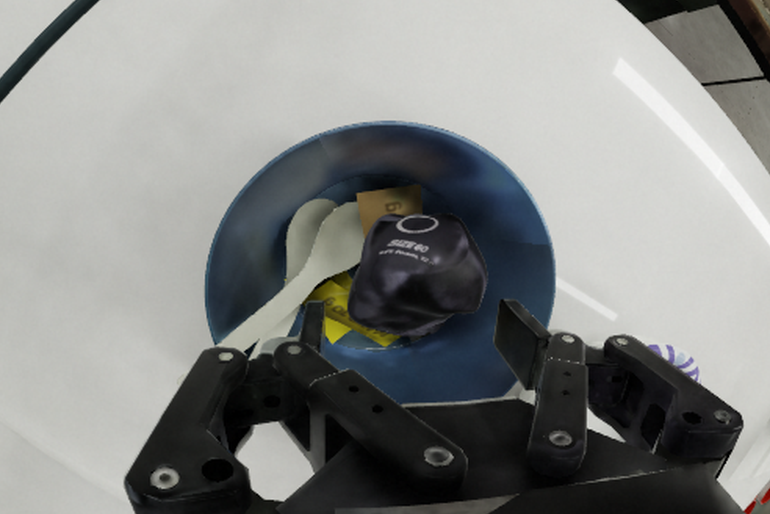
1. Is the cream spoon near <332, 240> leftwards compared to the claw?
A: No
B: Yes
B
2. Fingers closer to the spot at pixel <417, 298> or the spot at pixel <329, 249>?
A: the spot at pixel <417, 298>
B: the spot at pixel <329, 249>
A
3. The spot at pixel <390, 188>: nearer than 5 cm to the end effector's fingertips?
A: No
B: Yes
A
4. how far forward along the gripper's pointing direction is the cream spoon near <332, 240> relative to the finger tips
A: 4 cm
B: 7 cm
B
